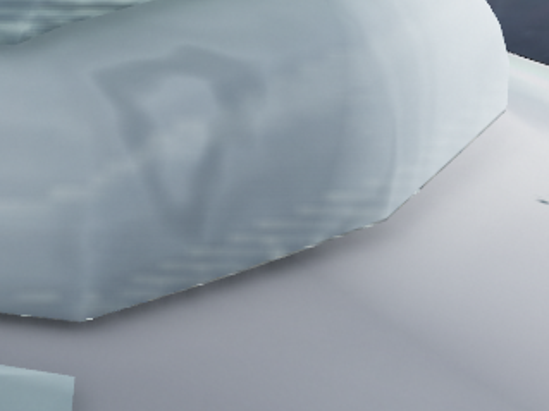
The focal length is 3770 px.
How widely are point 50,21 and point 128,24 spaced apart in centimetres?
3.3

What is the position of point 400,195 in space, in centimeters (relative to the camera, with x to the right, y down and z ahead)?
(4.0, -0.3, 120.2)

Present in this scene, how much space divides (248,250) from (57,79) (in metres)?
0.080

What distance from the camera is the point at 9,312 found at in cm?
103.9

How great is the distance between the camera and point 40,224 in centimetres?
104.7

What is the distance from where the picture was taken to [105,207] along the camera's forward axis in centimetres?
106.1

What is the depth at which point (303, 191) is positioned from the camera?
1144 mm

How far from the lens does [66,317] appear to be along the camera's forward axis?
104.5 centimetres

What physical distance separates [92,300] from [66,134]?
0.168 feet

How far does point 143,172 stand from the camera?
1081mm

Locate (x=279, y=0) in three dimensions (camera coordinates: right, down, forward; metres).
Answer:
(0.002, -0.065, 1.189)

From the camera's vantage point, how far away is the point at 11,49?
1.099m

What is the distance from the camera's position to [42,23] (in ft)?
3.630

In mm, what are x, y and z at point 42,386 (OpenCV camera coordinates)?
(-61, 47, 989)

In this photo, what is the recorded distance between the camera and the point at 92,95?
3.575ft
